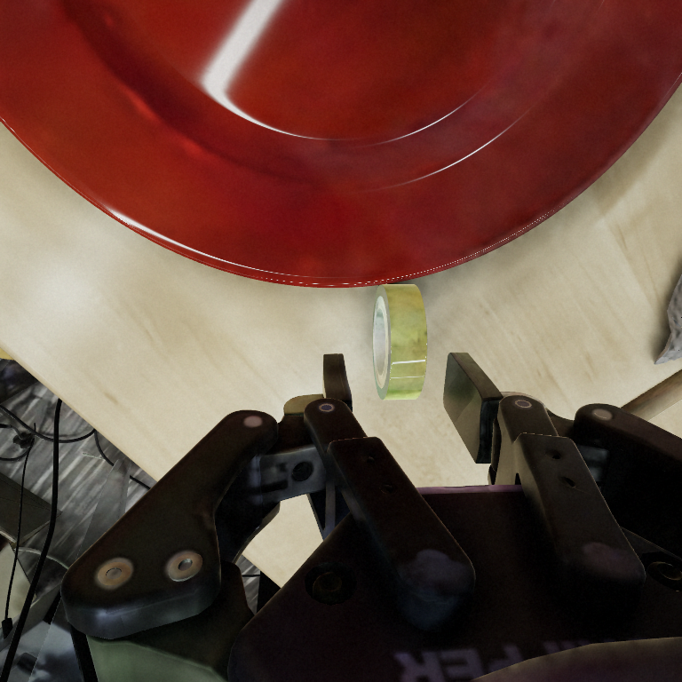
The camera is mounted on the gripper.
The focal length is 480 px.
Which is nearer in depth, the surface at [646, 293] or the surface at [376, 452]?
The surface at [376, 452]
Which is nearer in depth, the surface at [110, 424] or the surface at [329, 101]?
The surface at [329, 101]
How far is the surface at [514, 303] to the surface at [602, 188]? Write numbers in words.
Fifty-seven millimetres
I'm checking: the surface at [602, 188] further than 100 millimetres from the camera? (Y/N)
Y
